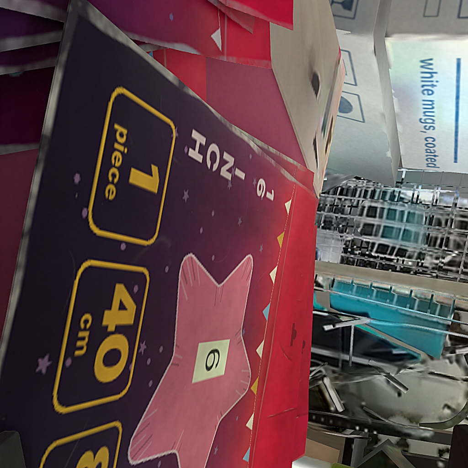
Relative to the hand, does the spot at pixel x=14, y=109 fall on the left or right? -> left
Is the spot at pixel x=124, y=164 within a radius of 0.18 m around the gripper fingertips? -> yes
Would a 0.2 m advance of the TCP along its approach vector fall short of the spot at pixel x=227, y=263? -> no
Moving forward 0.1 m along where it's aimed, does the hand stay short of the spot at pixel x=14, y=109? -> no
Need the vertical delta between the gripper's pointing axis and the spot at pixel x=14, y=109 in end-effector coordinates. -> 0.06 m up
